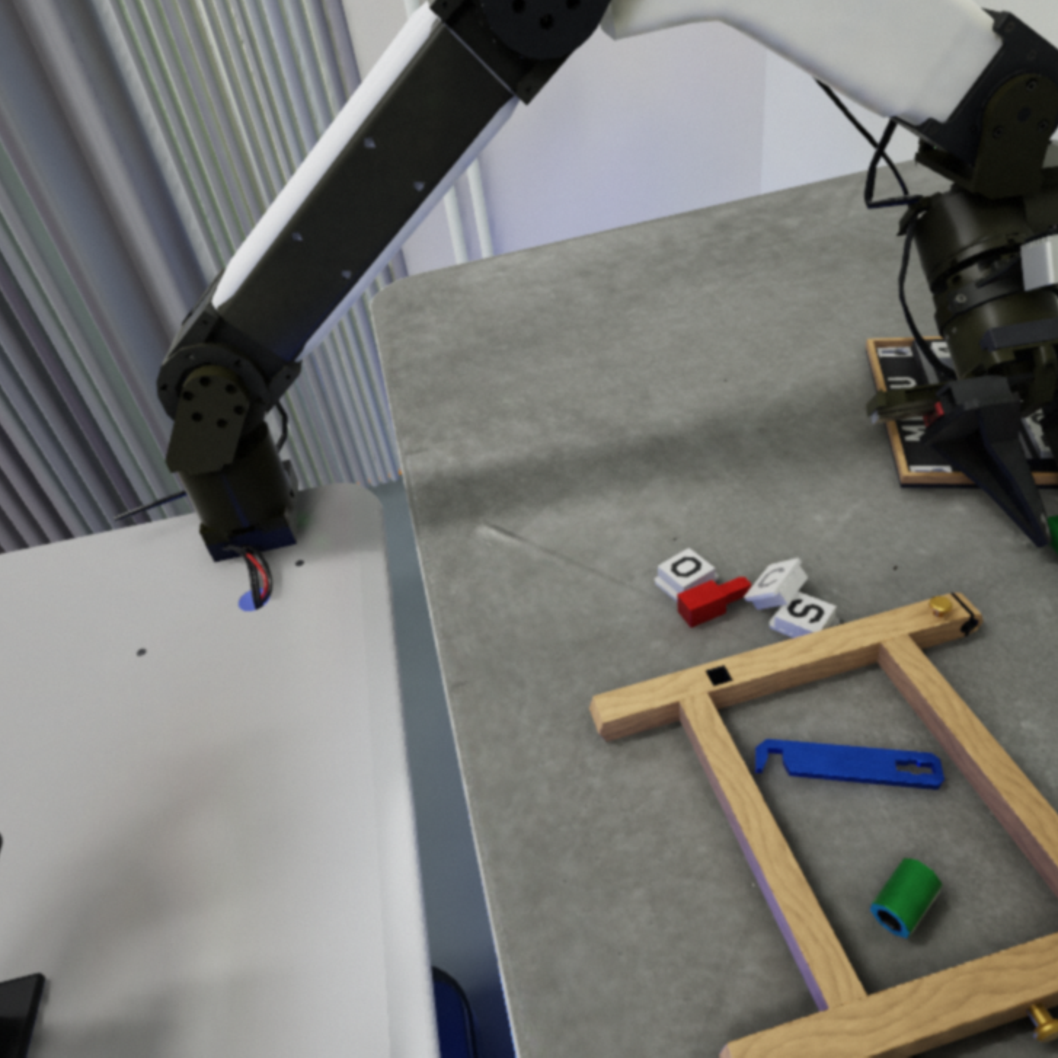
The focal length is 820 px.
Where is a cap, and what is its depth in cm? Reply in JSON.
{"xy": [916, 881], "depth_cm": 30.5}
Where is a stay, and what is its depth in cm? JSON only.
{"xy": [846, 770], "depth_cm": 35.5}
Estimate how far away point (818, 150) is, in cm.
136.6
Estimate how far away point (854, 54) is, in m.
0.392
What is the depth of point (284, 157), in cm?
136.4
